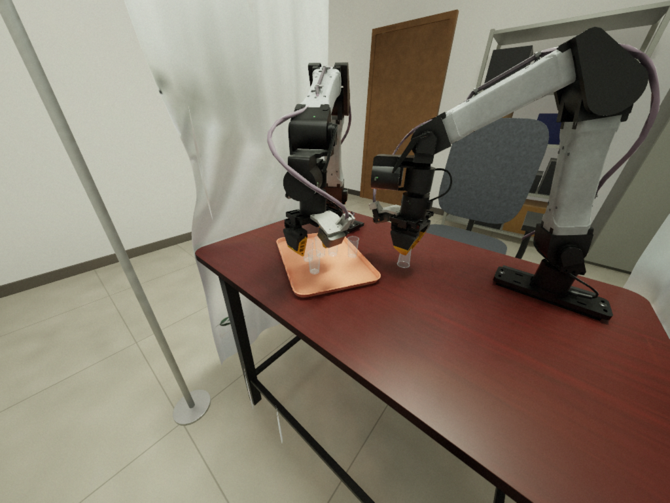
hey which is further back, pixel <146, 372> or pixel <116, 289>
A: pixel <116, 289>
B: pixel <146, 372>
A

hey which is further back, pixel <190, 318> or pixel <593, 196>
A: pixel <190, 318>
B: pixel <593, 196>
A

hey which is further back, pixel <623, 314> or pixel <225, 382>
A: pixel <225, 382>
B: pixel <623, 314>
A

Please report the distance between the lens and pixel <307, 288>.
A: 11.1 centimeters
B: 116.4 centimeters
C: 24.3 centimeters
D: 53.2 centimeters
D

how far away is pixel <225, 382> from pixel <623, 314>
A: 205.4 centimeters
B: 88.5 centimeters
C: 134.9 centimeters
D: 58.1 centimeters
C

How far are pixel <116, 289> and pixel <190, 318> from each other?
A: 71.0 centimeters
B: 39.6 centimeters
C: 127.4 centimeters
A

